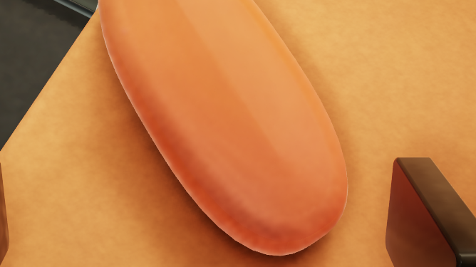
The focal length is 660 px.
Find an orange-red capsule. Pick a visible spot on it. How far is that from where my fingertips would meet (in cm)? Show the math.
Where the fingertips would meet: at (197, 181), depth ≈ 14.7 cm
Orange-red capsule: at (266, 162), depth ≈ 14.5 cm
Ahead = object depth - fingertip depth = 14.5 - 14.7 = -0.2 cm
Right of the fingertips ≈ 1.5 cm
Down from the fingertips ≈ -0.4 cm
Distance = √(ahead² + right² + down²) = √((-0.2)² + 1.5² + (-0.4)²) = 1.6 cm
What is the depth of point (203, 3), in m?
0.16
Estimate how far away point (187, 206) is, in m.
0.16
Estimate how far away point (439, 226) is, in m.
0.11
